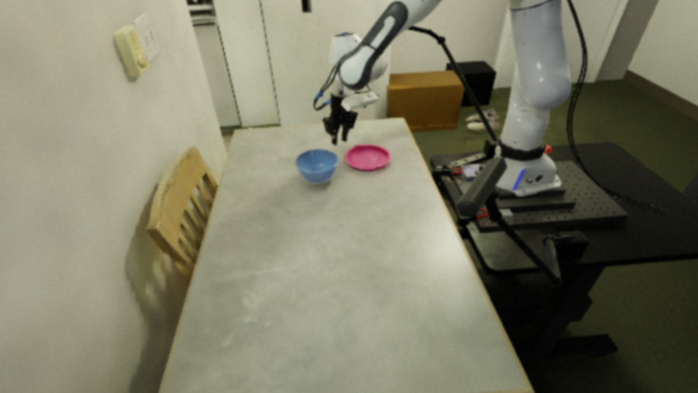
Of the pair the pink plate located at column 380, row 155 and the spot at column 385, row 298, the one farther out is the pink plate located at column 380, row 155.
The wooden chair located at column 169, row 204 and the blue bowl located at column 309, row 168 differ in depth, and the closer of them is the wooden chair.
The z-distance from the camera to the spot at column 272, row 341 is 0.82 metres.
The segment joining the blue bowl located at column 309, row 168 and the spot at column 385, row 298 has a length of 0.60 metres.
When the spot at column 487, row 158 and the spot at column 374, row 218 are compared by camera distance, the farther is the spot at column 487, row 158.
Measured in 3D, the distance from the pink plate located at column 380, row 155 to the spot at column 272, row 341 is 0.83 metres.
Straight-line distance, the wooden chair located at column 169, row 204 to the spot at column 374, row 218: 0.60 metres.
